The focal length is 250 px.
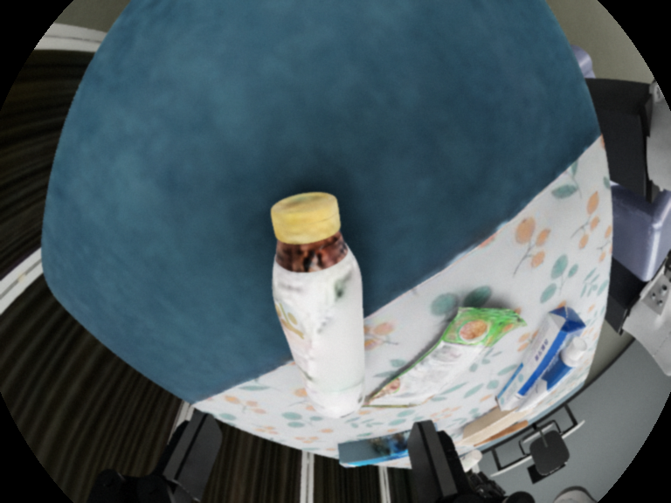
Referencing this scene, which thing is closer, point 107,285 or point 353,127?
point 353,127

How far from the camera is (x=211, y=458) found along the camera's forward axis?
72mm

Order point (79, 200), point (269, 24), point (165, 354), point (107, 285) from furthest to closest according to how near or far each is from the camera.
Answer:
point (165, 354) > point (107, 285) > point (79, 200) > point (269, 24)

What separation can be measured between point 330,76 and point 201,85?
8.8 centimetres

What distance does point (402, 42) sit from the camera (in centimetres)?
11.9

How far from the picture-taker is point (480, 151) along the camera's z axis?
0.510ft

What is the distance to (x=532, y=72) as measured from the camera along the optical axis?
0.119 meters

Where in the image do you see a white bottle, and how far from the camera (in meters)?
(324, 274), 0.138 meters

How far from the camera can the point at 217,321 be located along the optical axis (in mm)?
227

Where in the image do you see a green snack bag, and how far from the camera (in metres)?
(407, 386), 0.263 metres

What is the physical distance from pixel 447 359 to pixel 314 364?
15.5 cm

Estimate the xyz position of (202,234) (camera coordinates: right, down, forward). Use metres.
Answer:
(-0.107, -0.014, 0.181)

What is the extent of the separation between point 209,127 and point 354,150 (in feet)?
0.334

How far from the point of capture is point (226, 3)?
97 millimetres

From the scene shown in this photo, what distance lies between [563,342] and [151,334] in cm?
52.9

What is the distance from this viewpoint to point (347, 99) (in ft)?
0.458

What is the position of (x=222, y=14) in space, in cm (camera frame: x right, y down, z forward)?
(-7.6, -15.9, 10.2)

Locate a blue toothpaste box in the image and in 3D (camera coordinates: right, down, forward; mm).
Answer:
[550, 343], at (286, 123, 230)

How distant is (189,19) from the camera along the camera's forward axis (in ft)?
0.325

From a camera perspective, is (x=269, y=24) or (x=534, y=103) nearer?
(x=269, y=24)
